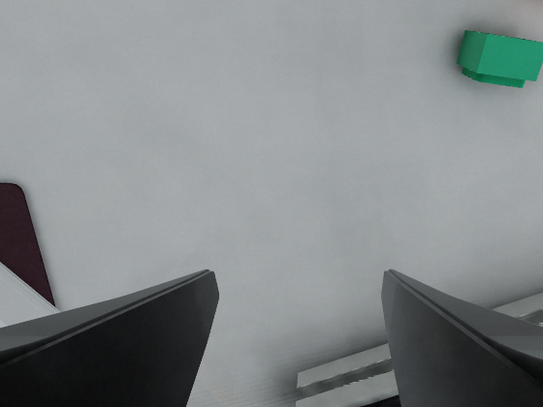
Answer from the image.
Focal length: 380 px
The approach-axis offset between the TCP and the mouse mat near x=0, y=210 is 123 millimeters.
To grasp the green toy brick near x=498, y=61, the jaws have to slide right.
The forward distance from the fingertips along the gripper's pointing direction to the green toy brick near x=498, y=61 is 113 millimeters.
